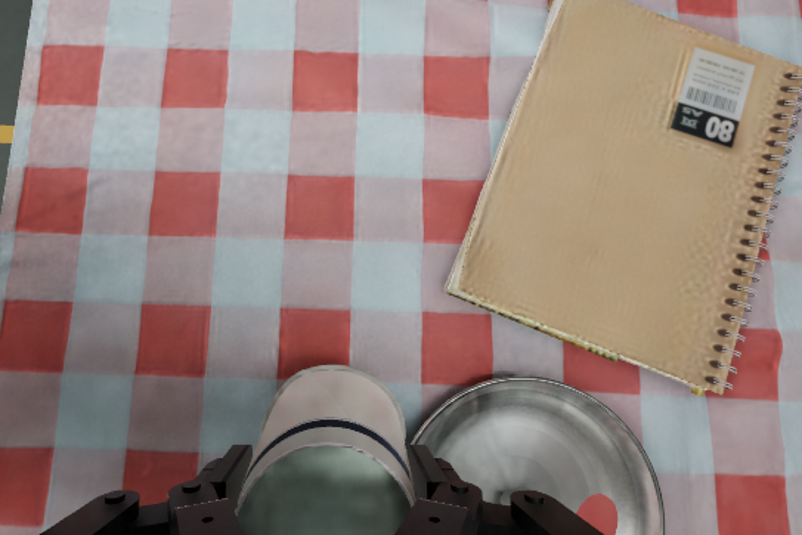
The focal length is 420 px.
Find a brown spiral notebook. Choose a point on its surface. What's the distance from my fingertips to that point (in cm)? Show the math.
Where the fingertips would meet: pixel (329, 474), depth ≈ 15.9 cm
Brown spiral notebook: pixel (678, 194), depth ≈ 24.5 cm
Forward = object depth - fingertip depth = 24.5 - 15.9 = 8.6 cm
Right of the fingertips ≈ 19.9 cm
Down from the fingertips ≈ -11.4 cm
Distance = sqrt(forward^2 + right^2 + down^2) = sqrt(8.6^2 + 19.9^2 + (-11.4)^2) = 24.5 cm
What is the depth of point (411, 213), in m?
0.250
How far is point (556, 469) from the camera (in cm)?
23.3
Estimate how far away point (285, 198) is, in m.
0.256
